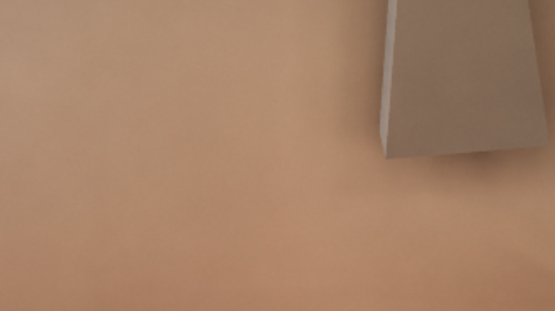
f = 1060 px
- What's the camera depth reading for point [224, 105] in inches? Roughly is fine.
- The depth is 23 inches.
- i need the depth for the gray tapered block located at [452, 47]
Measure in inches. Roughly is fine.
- 22 inches.
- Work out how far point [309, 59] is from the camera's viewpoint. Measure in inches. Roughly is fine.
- It's roughly 23 inches from the lens.
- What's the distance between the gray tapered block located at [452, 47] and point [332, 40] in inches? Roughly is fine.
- roughly 3 inches
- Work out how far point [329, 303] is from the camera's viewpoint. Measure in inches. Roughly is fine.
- That's 25 inches.
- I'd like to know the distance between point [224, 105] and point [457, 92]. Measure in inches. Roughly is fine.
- About 5 inches, straight-line.
